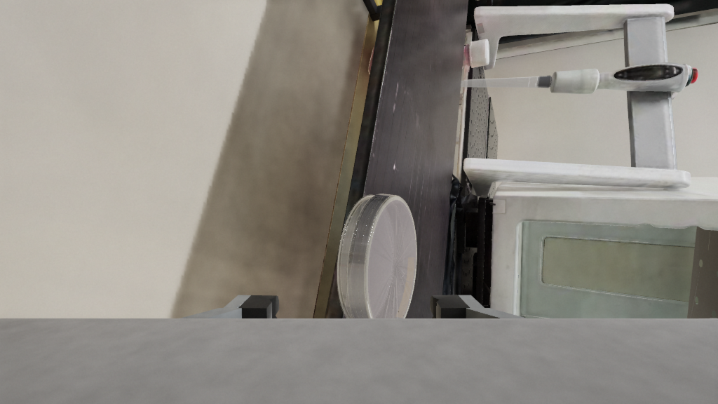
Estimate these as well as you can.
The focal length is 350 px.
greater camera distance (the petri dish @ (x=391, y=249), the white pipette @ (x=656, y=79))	The white pipette.
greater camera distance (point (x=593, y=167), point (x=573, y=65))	Point (x=573, y=65).
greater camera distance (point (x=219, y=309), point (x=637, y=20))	Point (x=637, y=20).
